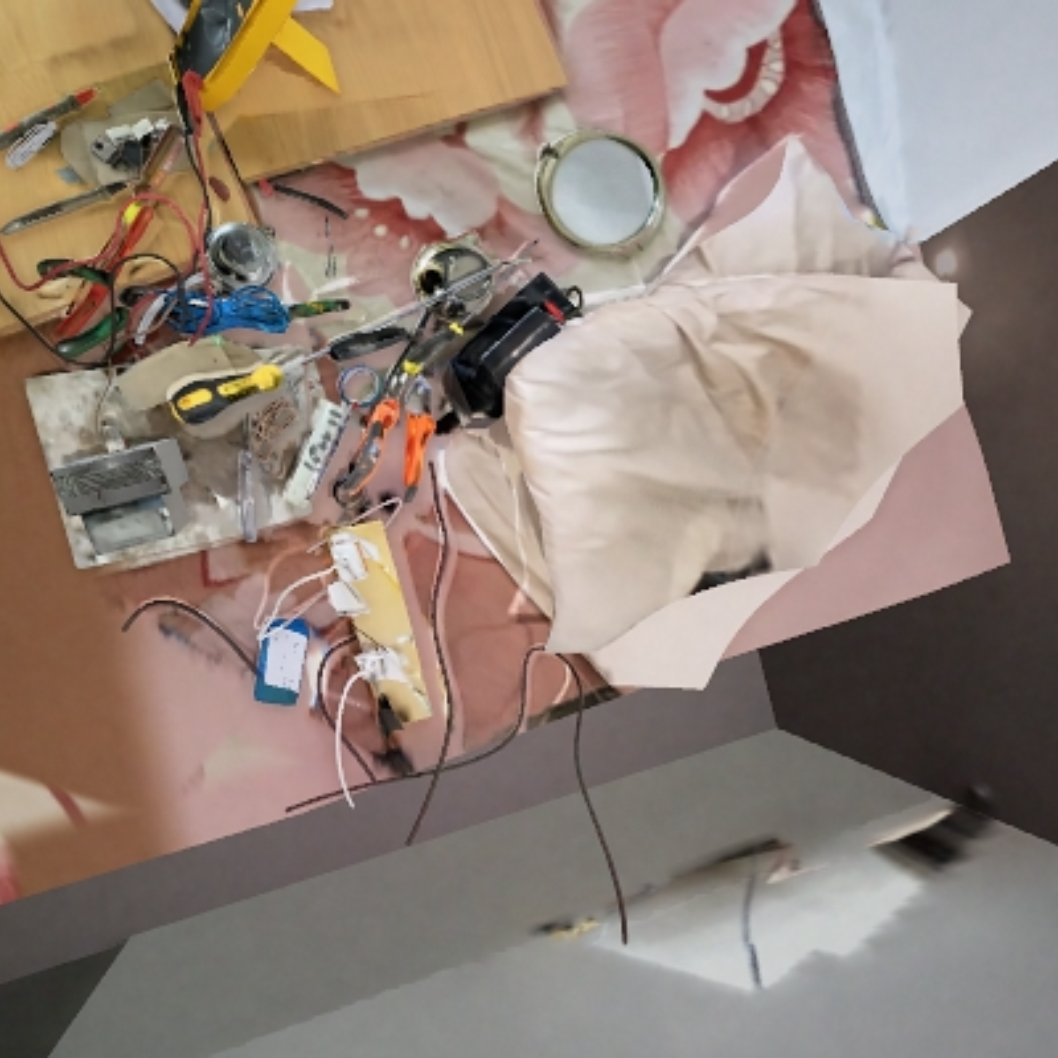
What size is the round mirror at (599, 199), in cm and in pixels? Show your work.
Physical size ≈ 16.7 cm
Edge pixels: (599, 130), (599, 253)
Size in the image = 253 - 130 = 123 px
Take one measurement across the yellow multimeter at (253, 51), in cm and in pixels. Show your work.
Physical size ≈ 16.4 cm
Edge pixels: (175, 75), (310, 34)
Size in the image = √((310 - 175)² + (75 - 34)²) = 141 px
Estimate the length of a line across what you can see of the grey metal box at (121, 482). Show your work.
Physical size ≈ 13.4 cm
Edge pixels: (101, 420), (142, 544)
Size in the image = √((142 - 101)² + (544 - 420)²) = 131 px
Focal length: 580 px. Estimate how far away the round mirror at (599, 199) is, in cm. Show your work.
Distance = focal length × physical size / size in the image = 580 × 16.7 / 123 = 78.7 cm
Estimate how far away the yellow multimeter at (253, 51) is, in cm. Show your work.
Distance = focal length × physical size / size in the image = 580 × 16.4 / 141 = 67.5 cm
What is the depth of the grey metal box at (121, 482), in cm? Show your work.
Distance = focal length × physical size / size in the image = 580 × 13.4 / 131 = 59.3 cm
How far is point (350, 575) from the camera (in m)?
0.614
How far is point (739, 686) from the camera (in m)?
1.403
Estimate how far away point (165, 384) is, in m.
0.662
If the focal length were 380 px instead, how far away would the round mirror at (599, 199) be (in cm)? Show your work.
Distance = focal length × physical size / size in the image = 380 × 16.7 / 123 = 51.6 cm
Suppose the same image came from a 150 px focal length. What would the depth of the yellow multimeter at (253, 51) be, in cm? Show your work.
Distance = focal length × physical size / size in the image = 150 × 16.4 / 141 = 17.4 cm
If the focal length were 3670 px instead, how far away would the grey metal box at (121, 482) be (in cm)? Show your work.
Distance = focal length × physical size / size in the image = 3670 × 13.4 / 131 = 375.4 cm
